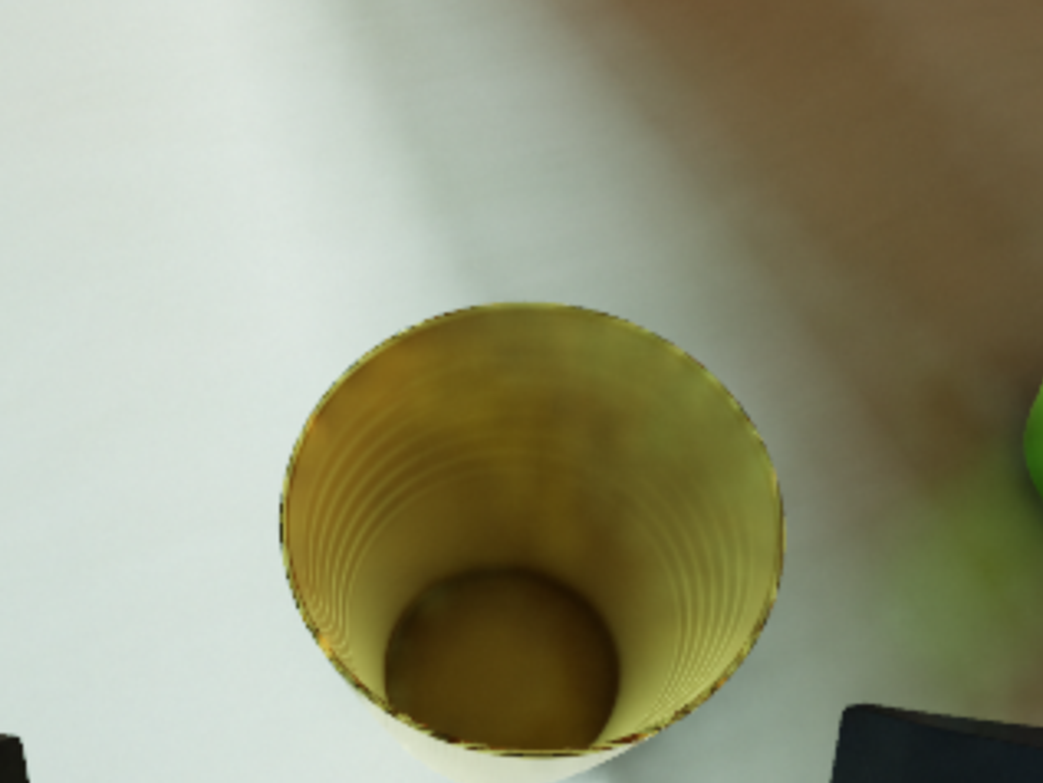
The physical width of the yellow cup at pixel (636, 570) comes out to 8.1 centimetres.
